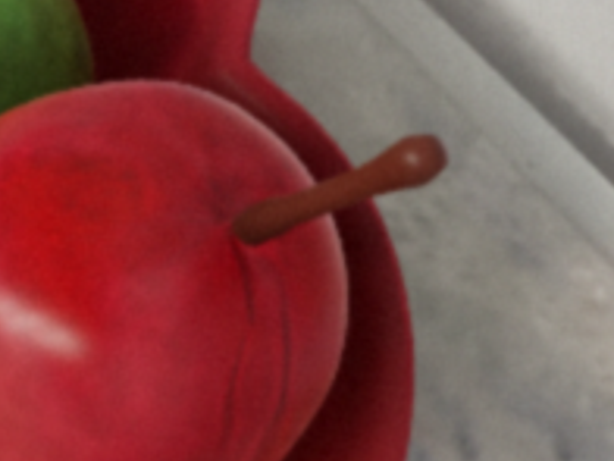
Depth to the spot at pixel (462, 255), please. Spell it out.
Answer: Seventeen centimetres
Distance between the spot at pixel (20, 327) and the spot at pixel (424, 409) please
Spell it out.
Answer: Nine centimetres
Which object has the greater depth, the spot at pixel (336, 26) or the spot at pixel (361, 293)?
Answer: The spot at pixel (336, 26)
How much depth separates the spot at pixel (20, 327) from the spot at pixel (424, 409)? Spell it out.
Answer: Eight centimetres
The spot at pixel (452, 418): less than 8 centimetres from camera? Yes or no?
Answer: No
How much is the distance from the spot at pixel (117, 183) to the spot at pixel (336, 26)? Spell it out.
Answer: Twelve centimetres
Quick one: depth of the spot at pixel (117, 183)? Spell it out.
Answer: Eight centimetres
Distance from the spot at pixel (361, 293) to the spot at pixel (462, 255)? Spell it out.
Answer: Six centimetres
